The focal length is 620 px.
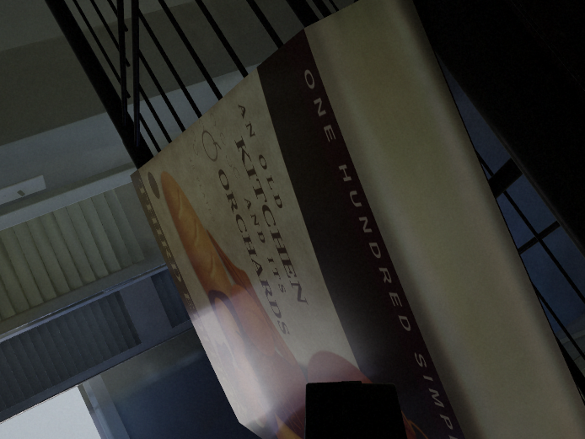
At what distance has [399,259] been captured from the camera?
4.57 inches

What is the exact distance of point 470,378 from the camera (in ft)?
0.394

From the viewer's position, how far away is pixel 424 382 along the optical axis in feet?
0.404

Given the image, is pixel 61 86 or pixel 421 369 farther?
pixel 61 86

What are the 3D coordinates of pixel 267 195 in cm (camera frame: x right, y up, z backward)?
(-0.6, 0.6, -15.7)

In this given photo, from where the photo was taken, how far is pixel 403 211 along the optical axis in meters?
0.117

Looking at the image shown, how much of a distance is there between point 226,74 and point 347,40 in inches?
51.41

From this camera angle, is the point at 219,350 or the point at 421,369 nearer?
the point at 421,369

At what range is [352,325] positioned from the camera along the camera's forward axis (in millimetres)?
142

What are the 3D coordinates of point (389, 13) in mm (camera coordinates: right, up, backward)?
(18, 39, -119)

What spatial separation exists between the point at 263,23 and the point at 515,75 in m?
0.109

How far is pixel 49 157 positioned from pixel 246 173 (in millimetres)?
1249

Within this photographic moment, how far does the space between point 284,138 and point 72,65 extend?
1.286 metres

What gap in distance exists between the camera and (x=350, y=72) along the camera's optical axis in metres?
0.115

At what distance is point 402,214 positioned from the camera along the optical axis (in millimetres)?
117

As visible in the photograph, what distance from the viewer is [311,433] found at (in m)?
0.068

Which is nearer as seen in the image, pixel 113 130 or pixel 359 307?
pixel 359 307

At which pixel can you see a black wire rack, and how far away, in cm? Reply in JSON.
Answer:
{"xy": [564, 156], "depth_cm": 10.6}
